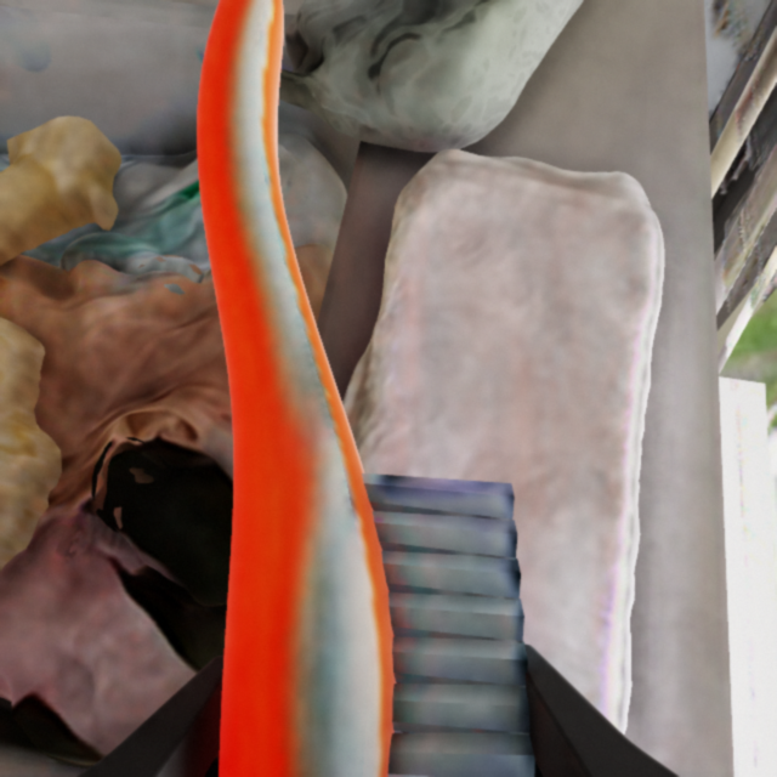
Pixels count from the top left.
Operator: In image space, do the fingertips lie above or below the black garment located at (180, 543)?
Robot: below
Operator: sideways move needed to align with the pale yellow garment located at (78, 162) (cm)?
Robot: left by 13.8 cm
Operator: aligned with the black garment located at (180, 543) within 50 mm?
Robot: no
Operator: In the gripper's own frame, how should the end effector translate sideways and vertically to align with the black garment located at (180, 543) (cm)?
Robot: left by 8.1 cm / down by 8.4 cm
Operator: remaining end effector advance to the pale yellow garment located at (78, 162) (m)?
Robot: 0.267 m
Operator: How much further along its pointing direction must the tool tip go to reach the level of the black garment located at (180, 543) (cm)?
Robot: 16.9 cm
